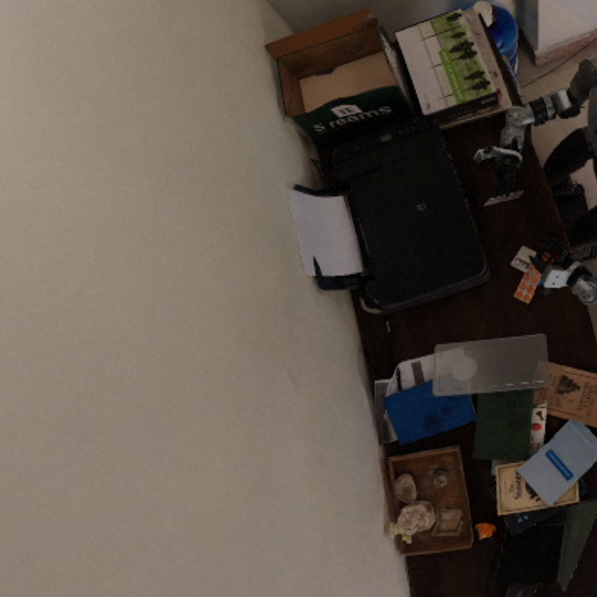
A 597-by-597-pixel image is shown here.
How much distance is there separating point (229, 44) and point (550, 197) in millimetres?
919

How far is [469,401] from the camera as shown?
124.8 cm

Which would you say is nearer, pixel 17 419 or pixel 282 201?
pixel 17 419

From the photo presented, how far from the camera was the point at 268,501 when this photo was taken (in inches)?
30.73

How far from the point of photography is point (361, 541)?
42.24 inches

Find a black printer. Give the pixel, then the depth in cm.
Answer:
[411, 226], 120.7 cm

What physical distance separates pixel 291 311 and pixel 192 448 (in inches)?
17.59

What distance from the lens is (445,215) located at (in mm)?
1175

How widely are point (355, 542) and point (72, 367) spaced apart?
803mm

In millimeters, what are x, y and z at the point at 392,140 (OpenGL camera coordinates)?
(245, 398, -1240)

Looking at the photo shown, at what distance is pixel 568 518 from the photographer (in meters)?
1.090

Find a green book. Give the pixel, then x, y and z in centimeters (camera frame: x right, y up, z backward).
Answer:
(510, 419), at (53.0, -32.3, -119.2)

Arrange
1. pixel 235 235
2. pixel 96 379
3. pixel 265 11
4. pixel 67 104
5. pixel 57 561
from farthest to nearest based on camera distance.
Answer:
1. pixel 265 11
2. pixel 235 235
3. pixel 67 104
4. pixel 96 379
5. pixel 57 561

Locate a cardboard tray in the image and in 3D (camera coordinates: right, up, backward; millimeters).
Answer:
(446,495), at (396, -543, -1271)

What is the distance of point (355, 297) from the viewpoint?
142.9cm

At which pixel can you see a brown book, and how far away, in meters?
(559, 396), 1.170 meters

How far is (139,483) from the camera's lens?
1.784 feet

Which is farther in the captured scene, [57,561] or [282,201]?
[282,201]

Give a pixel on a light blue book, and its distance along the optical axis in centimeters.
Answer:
(561, 474), 110.4 centimeters

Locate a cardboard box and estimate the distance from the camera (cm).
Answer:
[393, 107], 126.8 cm

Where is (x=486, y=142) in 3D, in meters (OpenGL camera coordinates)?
(0.530, 0.414, -1.295)

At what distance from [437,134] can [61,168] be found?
37.31 inches

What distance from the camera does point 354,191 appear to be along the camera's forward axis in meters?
1.273
